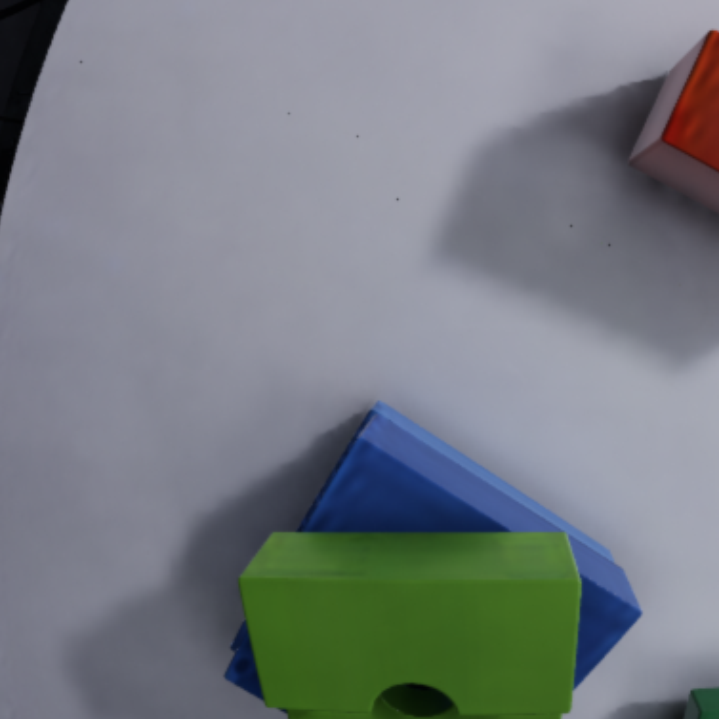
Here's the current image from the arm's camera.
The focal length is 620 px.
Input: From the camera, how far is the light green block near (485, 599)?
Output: 94 millimetres
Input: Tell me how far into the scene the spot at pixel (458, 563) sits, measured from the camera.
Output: 100 millimetres
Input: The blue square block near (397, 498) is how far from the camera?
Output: 115 millimetres
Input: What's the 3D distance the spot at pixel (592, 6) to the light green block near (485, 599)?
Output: 131 millimetres
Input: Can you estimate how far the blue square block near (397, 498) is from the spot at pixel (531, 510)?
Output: 35 millimetres
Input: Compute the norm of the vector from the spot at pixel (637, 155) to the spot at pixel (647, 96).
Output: 21 millimetres
